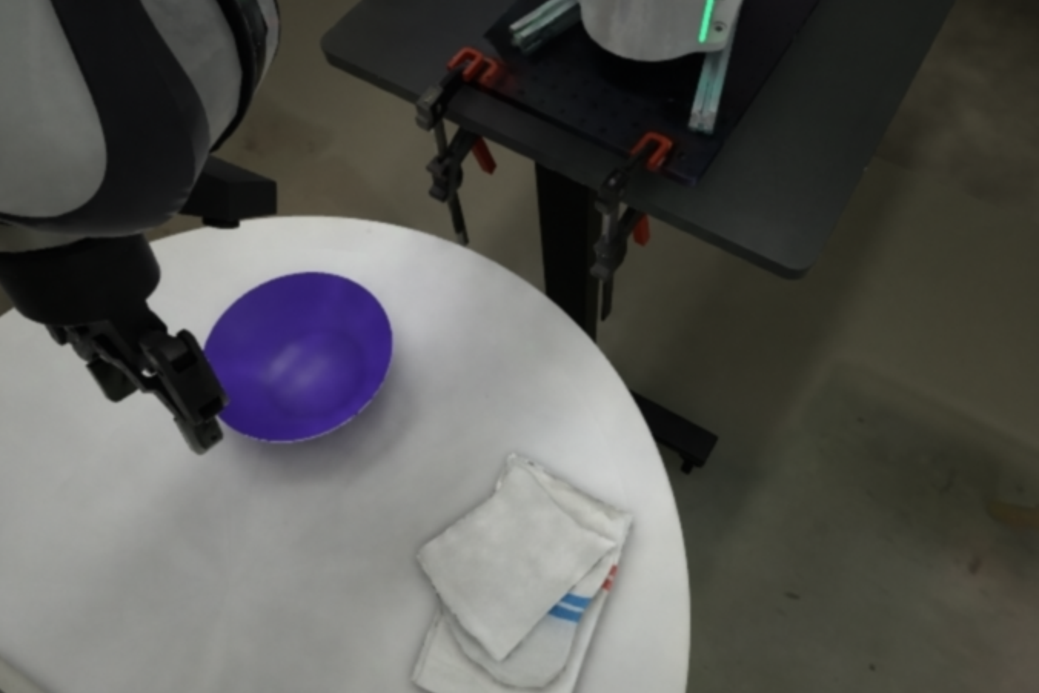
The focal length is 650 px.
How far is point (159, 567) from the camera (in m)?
0.650
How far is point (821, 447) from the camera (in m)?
1.478
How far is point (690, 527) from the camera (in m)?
1.406
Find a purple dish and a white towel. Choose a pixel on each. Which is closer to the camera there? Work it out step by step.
Purple dish: pixel (286, 363), depth ≈ 73.6 cm
White towel: pixel (541, 566), depth ≈ 62.6 cm
Depths: 62.6 < 73.6
Answer: white towel
